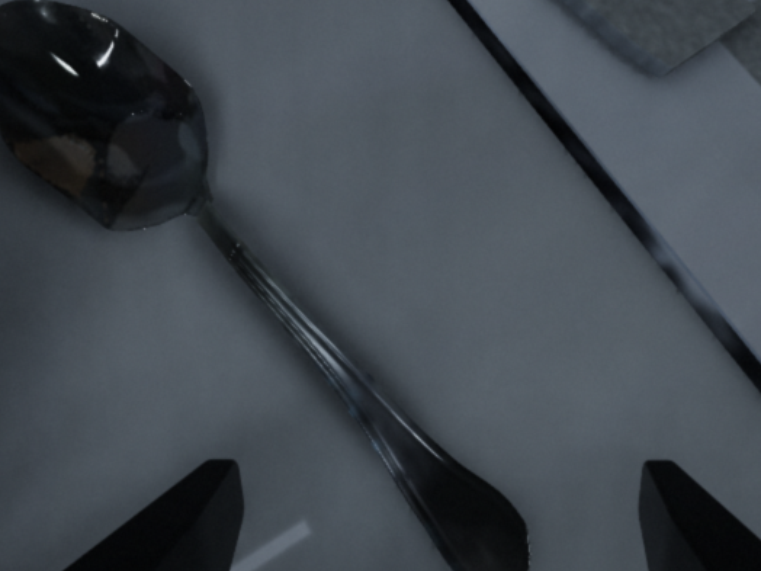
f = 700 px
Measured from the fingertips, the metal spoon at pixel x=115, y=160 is 16.0cm away.
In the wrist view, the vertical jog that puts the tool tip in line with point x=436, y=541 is 6.3cm down.
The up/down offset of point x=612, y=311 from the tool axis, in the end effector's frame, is 2.2cm down.
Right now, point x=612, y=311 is 10.8cm from the gripper tips.
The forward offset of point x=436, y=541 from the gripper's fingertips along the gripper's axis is 5.2cm.
